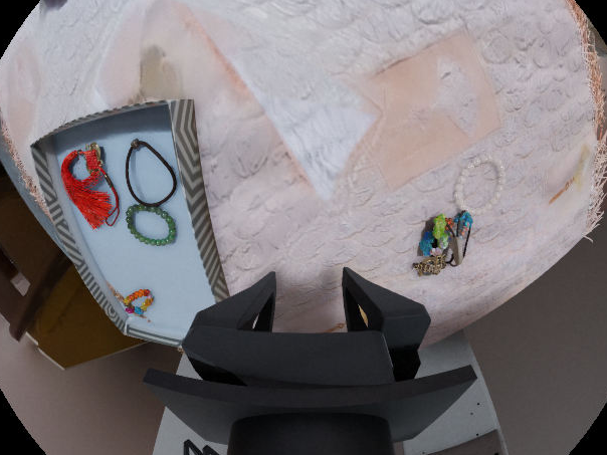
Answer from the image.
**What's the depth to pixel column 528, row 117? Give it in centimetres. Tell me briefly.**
14.7 cm from the camera.

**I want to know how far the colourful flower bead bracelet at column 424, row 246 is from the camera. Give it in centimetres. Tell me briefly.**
Looks like 22.3 cm.

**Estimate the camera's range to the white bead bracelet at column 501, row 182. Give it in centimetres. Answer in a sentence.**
I'd say 18.0 cm.

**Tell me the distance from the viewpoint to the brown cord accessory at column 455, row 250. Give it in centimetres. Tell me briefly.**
Approximately 20.9 cm.

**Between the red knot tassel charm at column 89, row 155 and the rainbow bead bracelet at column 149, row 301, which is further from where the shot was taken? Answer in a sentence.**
The rainbow bead bracelet is further away.

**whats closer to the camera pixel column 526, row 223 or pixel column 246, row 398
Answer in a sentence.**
It looks like pixel column 246, row 398 is nearer.

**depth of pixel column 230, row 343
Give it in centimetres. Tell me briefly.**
Around 7.2 cm.

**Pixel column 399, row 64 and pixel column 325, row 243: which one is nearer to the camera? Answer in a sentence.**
I'd say pixel column 399, row 64.

